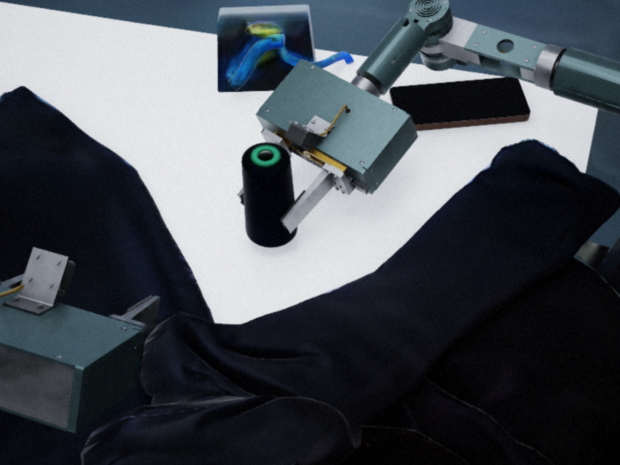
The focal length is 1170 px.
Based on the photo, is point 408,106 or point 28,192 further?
point 408,106

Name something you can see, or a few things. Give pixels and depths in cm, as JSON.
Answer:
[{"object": "black smartphone", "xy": [489, 109], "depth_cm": 138.3}, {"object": "black thread cone", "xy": [262, 197], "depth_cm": 117.5}]

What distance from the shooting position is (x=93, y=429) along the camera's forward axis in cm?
108.5

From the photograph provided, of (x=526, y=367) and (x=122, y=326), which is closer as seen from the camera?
(x=122, y=326)

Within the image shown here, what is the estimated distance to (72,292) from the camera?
3.872ft

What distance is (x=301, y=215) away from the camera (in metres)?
1.210

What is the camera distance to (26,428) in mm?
1084

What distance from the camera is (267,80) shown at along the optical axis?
4.688ft

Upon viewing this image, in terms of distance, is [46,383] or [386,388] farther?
[386,388]

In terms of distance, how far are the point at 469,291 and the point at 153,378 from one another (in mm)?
318

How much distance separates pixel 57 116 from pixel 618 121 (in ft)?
4.875

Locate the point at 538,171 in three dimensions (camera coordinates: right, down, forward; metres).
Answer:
(0.244, -0.065, 1.247)

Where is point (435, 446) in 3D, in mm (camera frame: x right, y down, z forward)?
(105, 180, 980)

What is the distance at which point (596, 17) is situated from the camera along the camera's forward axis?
2762mm

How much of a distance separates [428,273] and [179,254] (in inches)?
10.53

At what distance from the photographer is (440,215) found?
4.124 feet

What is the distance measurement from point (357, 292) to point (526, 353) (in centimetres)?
18.2

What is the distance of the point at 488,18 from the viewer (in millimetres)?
2768
